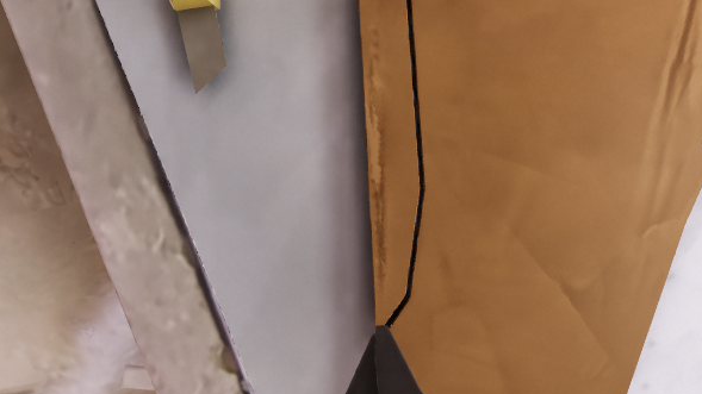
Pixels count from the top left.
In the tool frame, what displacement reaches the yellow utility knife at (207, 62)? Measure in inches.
2.7 inches to the left, 2.4 inches up and 3.7 inches forward

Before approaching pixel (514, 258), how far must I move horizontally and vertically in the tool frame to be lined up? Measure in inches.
2.3 inches to the right and 0.7 inches down

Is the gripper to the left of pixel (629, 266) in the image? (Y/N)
Y

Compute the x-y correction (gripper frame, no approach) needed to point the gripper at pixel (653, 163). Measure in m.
0.116 metres to the right and 0.022 metres up

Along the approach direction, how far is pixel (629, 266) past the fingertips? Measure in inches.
Around 2.6 inches

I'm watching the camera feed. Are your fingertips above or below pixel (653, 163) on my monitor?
Below

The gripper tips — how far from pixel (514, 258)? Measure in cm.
Around 9.1 centimetres

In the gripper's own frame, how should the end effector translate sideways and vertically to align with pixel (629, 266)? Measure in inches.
4.4 inches to the right and 0.8 inches down

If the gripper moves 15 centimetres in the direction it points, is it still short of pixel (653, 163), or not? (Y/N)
N

